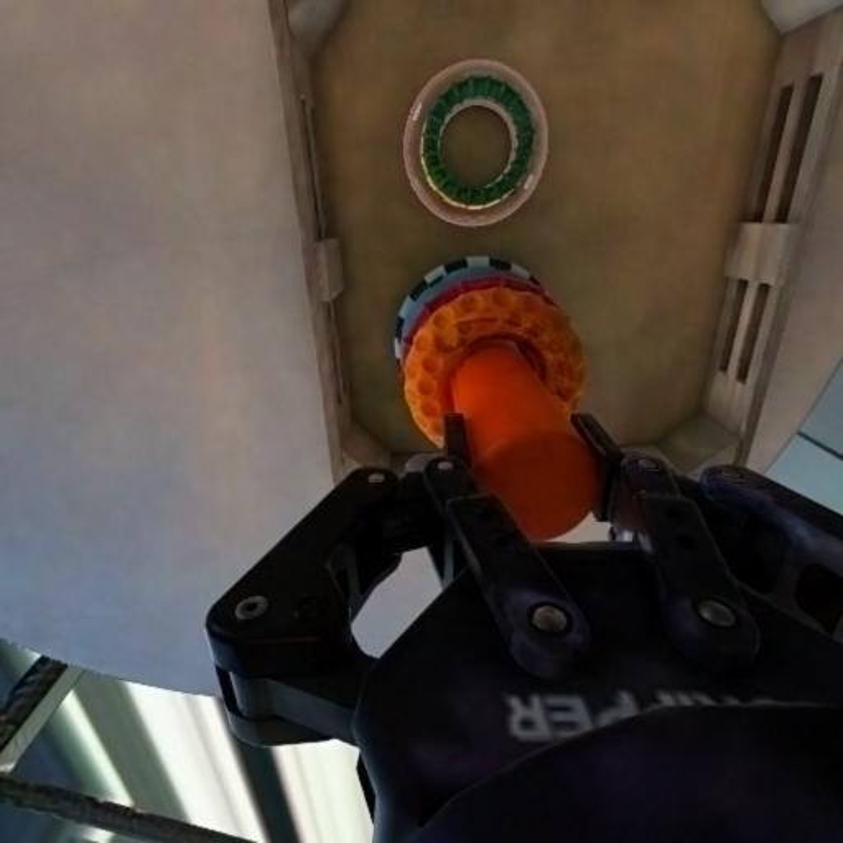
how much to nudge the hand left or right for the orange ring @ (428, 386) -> left 32 mm
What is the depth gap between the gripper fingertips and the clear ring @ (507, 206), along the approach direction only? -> 150 mm
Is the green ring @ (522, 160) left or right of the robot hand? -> right
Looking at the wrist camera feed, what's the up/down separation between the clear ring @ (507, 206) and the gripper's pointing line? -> up 79 mm
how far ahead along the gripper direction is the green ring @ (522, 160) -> 141 mm
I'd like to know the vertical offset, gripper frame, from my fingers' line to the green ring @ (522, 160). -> up 102 mm
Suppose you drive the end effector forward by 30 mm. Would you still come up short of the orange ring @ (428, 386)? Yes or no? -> yes
